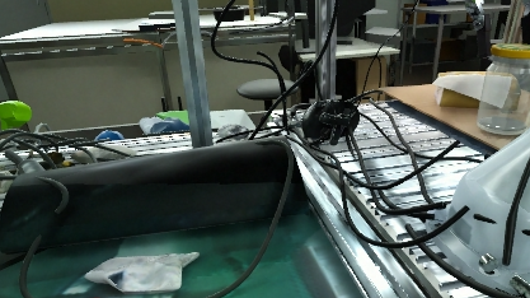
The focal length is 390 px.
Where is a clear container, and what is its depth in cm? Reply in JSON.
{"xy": [498, 102], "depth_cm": 59.5}
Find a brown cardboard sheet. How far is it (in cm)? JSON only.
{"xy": [462, 116], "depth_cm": 70.3}
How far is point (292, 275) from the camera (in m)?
0.418
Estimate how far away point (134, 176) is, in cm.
46.4
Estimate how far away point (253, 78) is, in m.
2.219
